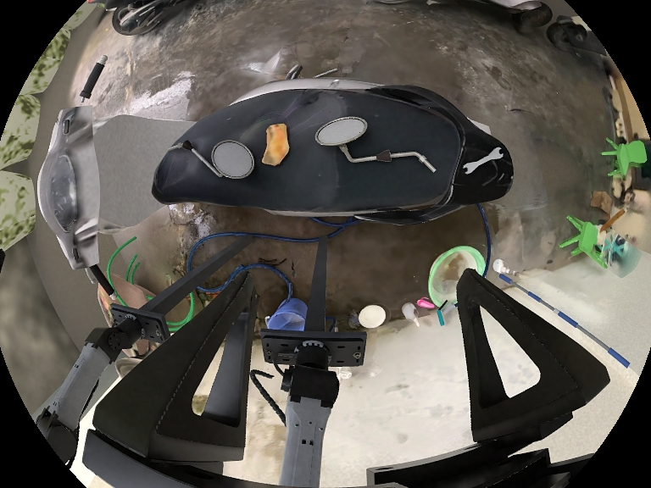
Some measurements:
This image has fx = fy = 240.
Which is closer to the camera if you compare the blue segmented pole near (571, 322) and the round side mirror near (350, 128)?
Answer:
The round side mirror
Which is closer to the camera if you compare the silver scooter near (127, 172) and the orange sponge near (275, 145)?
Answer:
The orange sponge
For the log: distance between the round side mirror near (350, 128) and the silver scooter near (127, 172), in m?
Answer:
About 0.785m
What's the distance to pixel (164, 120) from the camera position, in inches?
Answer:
About 28.5in
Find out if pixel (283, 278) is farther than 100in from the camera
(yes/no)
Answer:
No
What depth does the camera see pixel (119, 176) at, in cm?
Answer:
About 56.5cm
